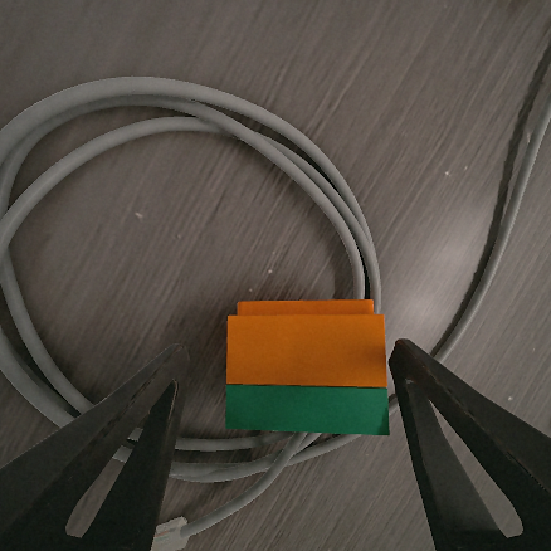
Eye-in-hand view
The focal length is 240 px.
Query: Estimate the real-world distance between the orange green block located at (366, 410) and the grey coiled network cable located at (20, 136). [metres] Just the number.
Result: 0.184
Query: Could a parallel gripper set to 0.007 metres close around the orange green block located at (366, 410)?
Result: No
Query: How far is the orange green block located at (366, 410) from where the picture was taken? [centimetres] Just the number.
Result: 9.4
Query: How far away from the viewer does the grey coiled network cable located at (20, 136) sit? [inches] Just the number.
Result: 4.1
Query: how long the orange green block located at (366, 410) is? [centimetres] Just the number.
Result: 6.4
